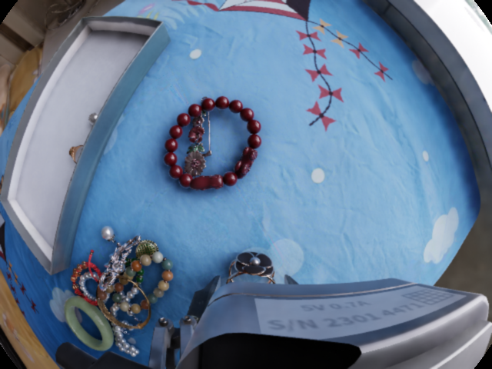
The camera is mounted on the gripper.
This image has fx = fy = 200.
For the shallow tray box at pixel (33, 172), what's the left/right correction for the gripper? 0.305 metres left
For the spot at pixel (329, 274), what's the left/right correction for the gripper? 0.074 metres right
For the dark red bead bracelet located at (247, 118), what's the left/right correction for the gripper? 0.004 metres left
